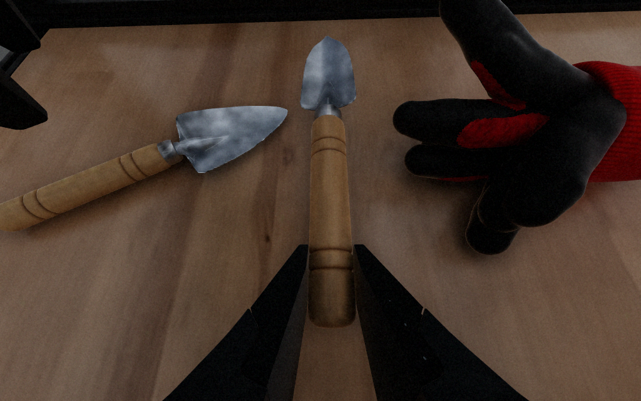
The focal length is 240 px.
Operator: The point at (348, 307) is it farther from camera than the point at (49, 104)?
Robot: No
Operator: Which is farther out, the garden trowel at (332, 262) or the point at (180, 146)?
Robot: The point at (180, 146)
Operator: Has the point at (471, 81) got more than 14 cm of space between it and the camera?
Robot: Yes
